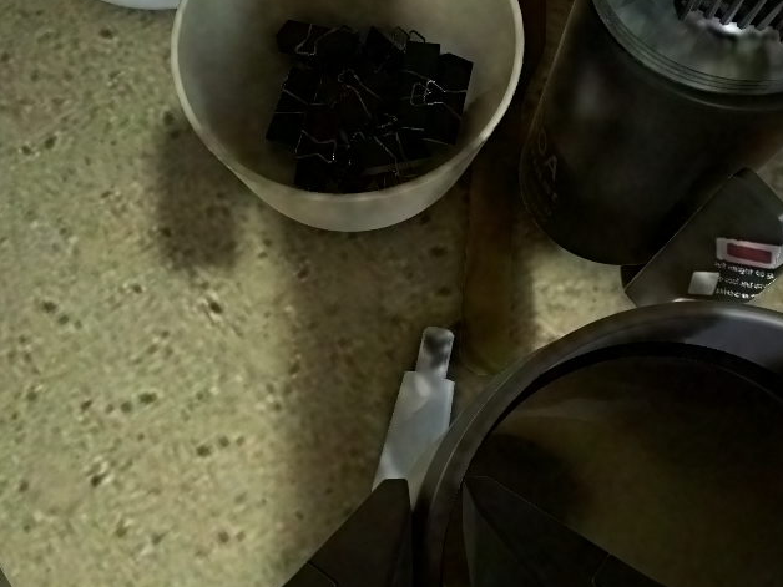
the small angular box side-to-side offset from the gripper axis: 129 mm right.
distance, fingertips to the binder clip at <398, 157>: 259 mm.
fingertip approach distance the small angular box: 151 mm.
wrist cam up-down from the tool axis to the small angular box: 25 mm up.
